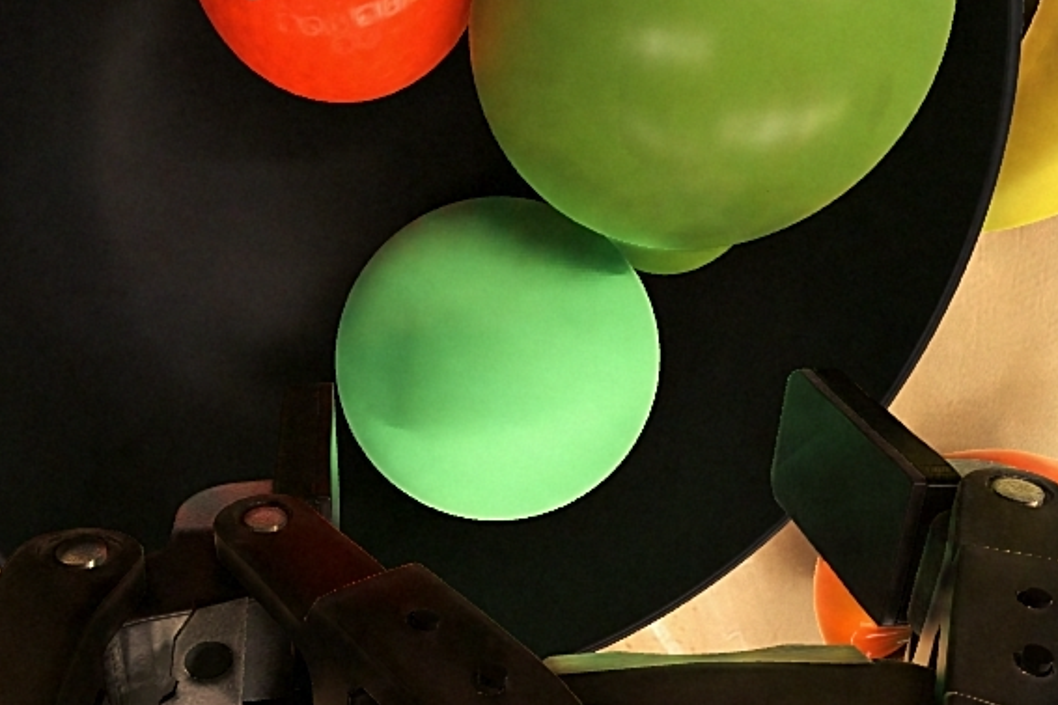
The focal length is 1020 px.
[INFO] the light green ball real width: 5.6 centimeters
